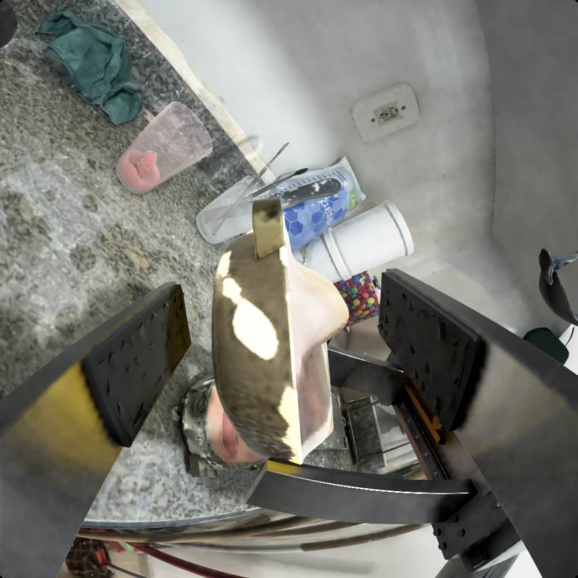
Prompt: Need the left-right offset of the green cloth at (104, 80) wrt the fingertips. I need it in mm. Return JSON. Positive means right.
Response: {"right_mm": -212}

Prompt: Given the gripper's current pointing direction, how far ahead of the fingertips is the spot at (19, 277) in mm? Return JSON.
Response: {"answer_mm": 39}

Prompt: Under 200 millimetres from my fingertips to the white container at (359, 233)? Return JSON.
Response: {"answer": false}

Prompt: How far is it, along the gripper's heading, from the fingertips to the green cloth at (104, 80) in mm? Return JSON.
Response: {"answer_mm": 192}

Prompt: How far is the clear cup at (174, 153) in front of your fingers, counting only the gripper's forward direction in mm? Return JSON.
Response: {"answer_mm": 170}

Prompt: Where's the spot at (19, 277) relative to the claw, left or right? Return JSON.
Response: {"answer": "left"}

